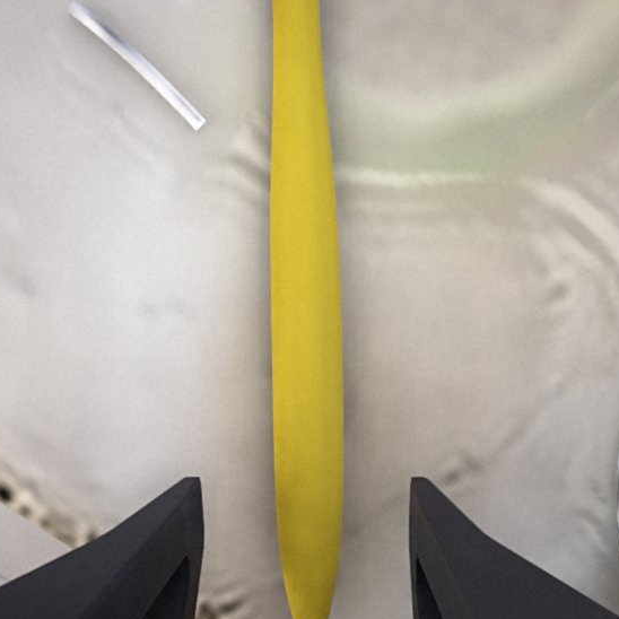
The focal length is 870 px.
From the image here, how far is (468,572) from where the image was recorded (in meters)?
0.108

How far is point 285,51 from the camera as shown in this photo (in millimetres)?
129

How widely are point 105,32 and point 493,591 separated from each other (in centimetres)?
9.7

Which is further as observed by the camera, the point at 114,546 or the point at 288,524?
the point at 288,524

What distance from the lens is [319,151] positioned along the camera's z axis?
0.134m

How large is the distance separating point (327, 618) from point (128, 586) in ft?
0.217

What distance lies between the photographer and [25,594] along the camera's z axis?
103 millimetres

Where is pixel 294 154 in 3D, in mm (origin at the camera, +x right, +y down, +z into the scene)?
(-2, -24, 134)

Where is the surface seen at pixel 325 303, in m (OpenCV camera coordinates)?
(0.003, -0.001, 0.143)

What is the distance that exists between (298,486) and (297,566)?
1.7 centimetres

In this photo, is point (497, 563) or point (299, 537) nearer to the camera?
point (497, 563)

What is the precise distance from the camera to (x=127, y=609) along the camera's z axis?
0.112m

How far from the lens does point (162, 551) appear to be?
0.422 ft

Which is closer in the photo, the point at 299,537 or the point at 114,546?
the point at 114,546

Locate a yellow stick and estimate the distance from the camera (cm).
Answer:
[312,533], 15.8 cm

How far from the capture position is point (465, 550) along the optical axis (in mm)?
115

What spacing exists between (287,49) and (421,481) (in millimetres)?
76

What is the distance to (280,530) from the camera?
16.2 cm
